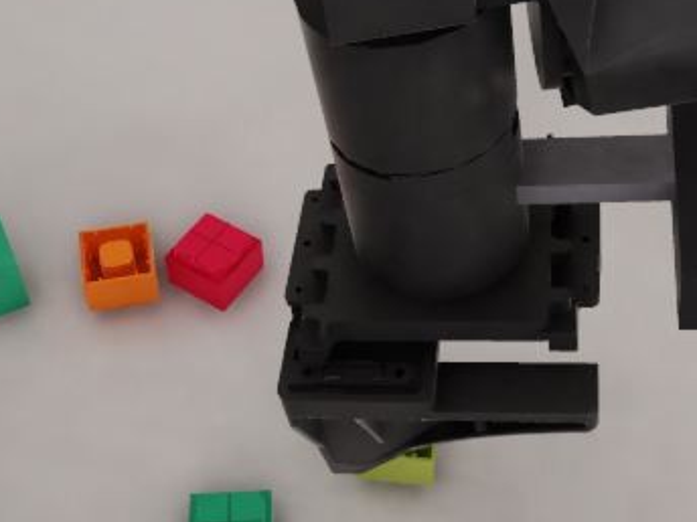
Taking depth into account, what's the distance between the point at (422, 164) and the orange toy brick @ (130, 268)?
246 millimeters.
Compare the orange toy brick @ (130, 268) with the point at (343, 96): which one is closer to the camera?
The point at (343, 96).
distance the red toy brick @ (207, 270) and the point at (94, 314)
58 millimeters.
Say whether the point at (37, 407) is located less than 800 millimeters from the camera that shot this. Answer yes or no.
Yes.
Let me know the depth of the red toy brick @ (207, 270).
553 millimeters.
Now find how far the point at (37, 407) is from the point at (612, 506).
245 millimeters.
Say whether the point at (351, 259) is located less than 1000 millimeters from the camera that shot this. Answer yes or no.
Yes.
